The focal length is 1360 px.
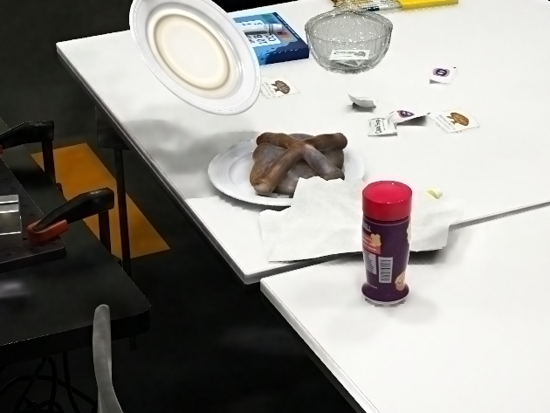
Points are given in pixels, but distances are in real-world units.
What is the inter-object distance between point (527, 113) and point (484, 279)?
0.430 metres

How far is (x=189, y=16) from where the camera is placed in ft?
5.471

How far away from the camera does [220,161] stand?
166.5cm

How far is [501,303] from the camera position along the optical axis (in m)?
1.386

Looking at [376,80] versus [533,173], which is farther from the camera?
[376,80]

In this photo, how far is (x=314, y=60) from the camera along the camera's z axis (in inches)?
77.71

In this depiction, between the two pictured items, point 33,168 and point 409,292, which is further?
point 33,168

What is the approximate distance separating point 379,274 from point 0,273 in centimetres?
40.6

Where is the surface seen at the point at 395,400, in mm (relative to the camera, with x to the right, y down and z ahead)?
(111, 178, 1244)

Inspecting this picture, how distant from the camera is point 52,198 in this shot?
1.598 metres

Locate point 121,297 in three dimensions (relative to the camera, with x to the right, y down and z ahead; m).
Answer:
(-0.159, 0.094, 1.399)

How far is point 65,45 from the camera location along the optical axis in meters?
2.052

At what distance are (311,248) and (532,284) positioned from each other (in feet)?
0.788

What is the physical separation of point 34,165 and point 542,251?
2.068 feet

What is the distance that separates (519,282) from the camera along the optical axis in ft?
4.662

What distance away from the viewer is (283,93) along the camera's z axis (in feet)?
6.129

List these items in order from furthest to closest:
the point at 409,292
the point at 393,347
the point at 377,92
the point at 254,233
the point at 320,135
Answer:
the point at 377,92, the point at 320,135, the point at 254,233, the point at 409,292, the point at 393,347

